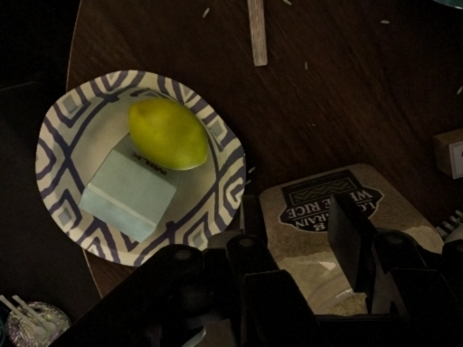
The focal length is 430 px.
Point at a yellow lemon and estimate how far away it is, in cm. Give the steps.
Pixel: (155, 135)
Edge pixels: (130, 133), (205, 133)
Size in pixels = 205 - 130 = 75 px
True size ≈ 5.1 cm
Depth = focal length * true size / size in pixels = 430 * 5.1 / 75 = 29.2 cm
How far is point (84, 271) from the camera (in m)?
1.14
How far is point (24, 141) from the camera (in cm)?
107.2
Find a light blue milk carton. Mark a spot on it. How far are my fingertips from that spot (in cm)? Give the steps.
Where the fingertips would meet: pixel (293, 217), depth ≈ 17.3 cm
Light blue milk carton: pixel (124, 190), depth ≈ 27.5 cm
Ahead = object depth - fingertip depth = 27.5 - 17.3 = 10.2 cm
Right of the fingertips ≈ -9.4 cm
Down from the fingertips ≈ -0.7 cm
Total distance = sqrt(ahead^2 + right^2 + down^2) = sqrt(10.2^2 + (-9.4)^2 + (-0.7)^2) = 13.9 cm
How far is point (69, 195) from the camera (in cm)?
32.7
